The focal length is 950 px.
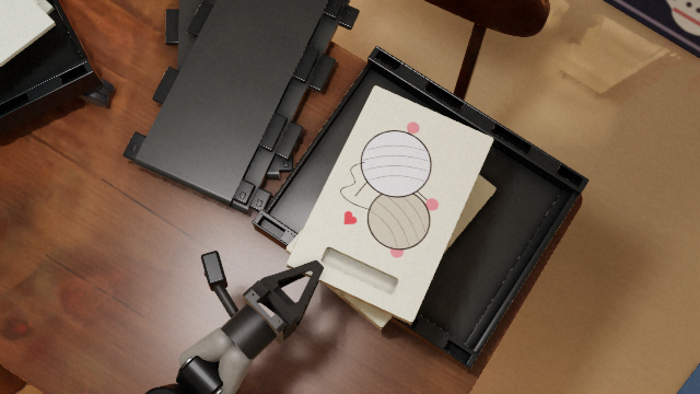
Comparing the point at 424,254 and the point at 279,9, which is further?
the point at 279,9

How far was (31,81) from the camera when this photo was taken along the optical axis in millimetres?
1379

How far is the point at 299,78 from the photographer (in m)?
1.425

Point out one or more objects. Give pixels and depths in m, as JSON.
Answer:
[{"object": "cream door panel", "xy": [410, 159], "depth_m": 1.249}, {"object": "black side panel", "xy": [186, 148], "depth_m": 1.395}]

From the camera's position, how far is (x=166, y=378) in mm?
1373

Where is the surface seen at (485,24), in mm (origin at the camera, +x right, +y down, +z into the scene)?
(210, -268, 1474)

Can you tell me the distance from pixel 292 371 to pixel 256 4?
55.3 centimetres

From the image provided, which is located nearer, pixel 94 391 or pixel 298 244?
pixel 298 244

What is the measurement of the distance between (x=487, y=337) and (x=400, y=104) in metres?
0.353

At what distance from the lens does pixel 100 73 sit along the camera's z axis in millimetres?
1471

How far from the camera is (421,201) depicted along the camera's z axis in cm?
123.2

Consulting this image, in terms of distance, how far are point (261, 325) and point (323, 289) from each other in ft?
0.846

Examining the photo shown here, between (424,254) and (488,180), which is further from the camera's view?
(488,180)

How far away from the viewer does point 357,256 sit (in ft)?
3.955

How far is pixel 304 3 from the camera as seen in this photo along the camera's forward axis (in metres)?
1.446

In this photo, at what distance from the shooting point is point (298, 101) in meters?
1.429

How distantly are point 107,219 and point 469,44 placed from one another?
0.651 metres

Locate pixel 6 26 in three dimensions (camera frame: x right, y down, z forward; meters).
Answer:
(-0.459, -0.227, 1.267)
